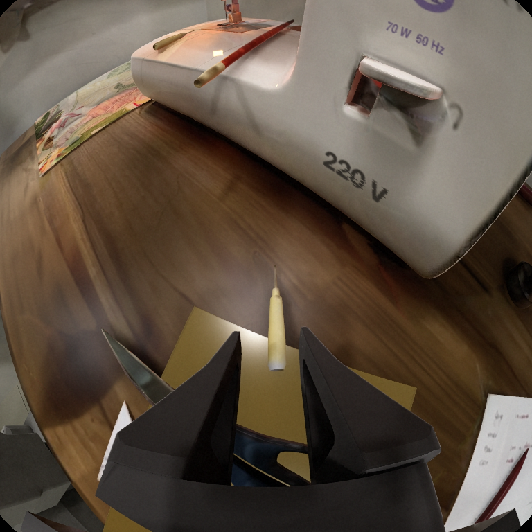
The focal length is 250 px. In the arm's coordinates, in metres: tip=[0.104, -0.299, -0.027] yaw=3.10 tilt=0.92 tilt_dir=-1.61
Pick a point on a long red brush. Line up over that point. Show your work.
Long red brush: at (230, 60)
Where the gripper would land: (269, 343)
Gap right in the picture ~ -0.023 m
Gap up in the picture ~ 0.151 m
Picture right, in the arm's axes = (cos(yaw), sin(yaw)) = (cos(3.10), sin(3.10)) = (-0.999, 0.042)
Picture up, in the arm's axes = (-sin(yaw), cos(yaw)) = (-0.042, -0.999)
Move = gap right * picture right + gap up * picture up = -0.023 * (-0.999, 0.042) + 0.151 * (-0.042, -0.999) = (0.017, -0.152) m
Goal = tip + move = (0.104, -0.299) + (0.017, -0.152) = (0.121, -0.451) m
Length of the move = sqrt(0.017**2 + (-0.152)**2) = 0.153 m
Lined up before moving (within 0.02 m)? 0.153 >= 0.02, so no
